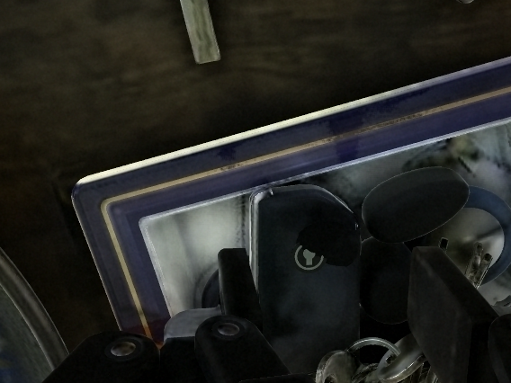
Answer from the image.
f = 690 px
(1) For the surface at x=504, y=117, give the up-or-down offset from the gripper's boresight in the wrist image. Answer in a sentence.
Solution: In the end effector frame, the vertical misalignment between the approach axis and the surface at x=504, y=117 is 1.3 inches up.
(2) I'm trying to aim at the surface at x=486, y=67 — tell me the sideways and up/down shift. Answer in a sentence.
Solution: Relative to where the gripper currently aims, the surface at x=486, y=67 lies 2.0 inches right and 1.9 inches up.
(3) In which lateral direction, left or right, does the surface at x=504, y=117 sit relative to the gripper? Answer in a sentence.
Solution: Compared with the jaws, the surface at x=504, y=117 is off to the right.
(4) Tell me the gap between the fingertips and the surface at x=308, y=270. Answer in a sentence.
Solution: The distance separating the surface at x=308, y=270 from the fingertips is 1.5 inches.
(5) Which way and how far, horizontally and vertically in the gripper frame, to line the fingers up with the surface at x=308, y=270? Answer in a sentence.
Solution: To center the surface at x=308, y=270 on the tool axis, the gripper moves 0.1 inches right and 0.5 inches down.
